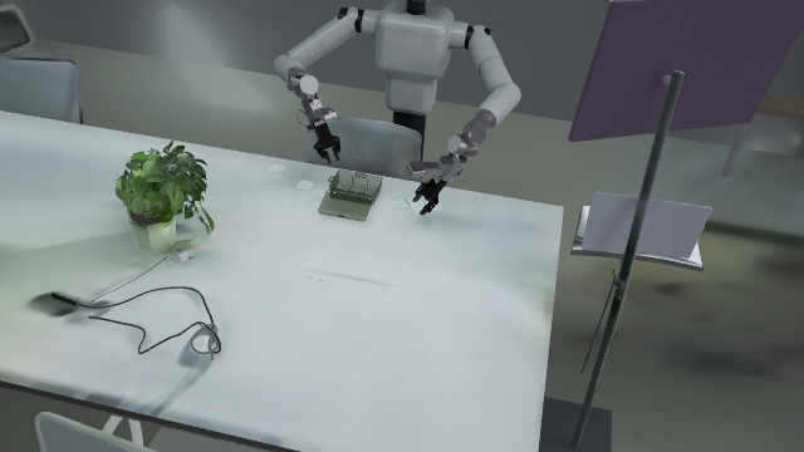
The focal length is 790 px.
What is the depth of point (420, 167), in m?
2.40
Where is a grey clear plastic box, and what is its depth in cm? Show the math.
Position in the image: (356, 195)
Edge pixels: (326, 190), (375, 199)
Size in pixels = √((375 − 326)² + (199 − 190)²) = 50 px
Physical size ≈ 17.0 cm
Distance = focal length × physical size ÷ size in pixels = 790 × 17.0 ÷ 50 = 268.6 cm
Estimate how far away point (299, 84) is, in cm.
258.3
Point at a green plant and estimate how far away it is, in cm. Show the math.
Position in the image: (151, 190)
Edge pixels: (130, 224), (193, 154)
Size in pixels = √((193 − 130)² + (224 − 154)²) = 94 px
Physical size ≈ 28.4 cm
Distance = focal length × physical size ÷ size in pixels = 790 × 28.4 ÷ 94 = 238.7 cm
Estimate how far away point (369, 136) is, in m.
2.85
